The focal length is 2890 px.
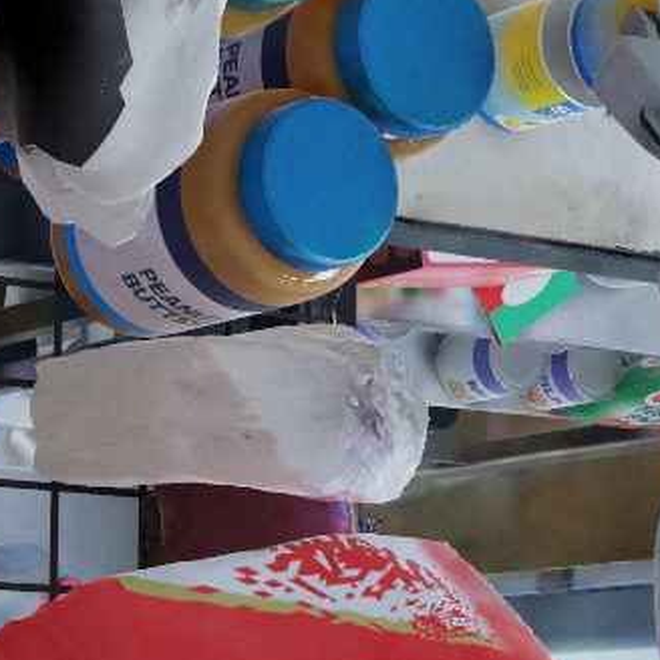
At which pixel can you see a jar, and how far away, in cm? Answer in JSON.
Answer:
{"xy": [288, 168], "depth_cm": 143.7}

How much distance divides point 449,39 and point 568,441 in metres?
1.80

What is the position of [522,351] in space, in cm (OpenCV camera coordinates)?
(19.1, 2.1, 287.3)

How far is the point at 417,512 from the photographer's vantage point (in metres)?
3.50

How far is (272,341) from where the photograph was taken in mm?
1492

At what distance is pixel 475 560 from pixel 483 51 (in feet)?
6.33

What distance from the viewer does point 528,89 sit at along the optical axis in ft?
5.64

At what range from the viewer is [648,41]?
1575mm

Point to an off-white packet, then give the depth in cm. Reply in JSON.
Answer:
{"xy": [135, 403], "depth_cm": 146.8}

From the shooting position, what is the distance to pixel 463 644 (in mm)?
1457

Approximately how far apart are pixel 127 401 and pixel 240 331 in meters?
1.00

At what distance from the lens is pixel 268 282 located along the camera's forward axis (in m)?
1.46

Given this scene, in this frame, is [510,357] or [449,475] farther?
[449,475]

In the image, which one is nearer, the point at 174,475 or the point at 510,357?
the point at 174,475

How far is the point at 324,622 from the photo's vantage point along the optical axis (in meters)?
1.41

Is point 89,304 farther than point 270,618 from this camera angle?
Yes

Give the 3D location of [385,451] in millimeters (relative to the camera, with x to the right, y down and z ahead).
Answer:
(29, 64, 1532)

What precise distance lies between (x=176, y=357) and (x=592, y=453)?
191.4 centimetres

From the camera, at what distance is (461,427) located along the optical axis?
3416mm
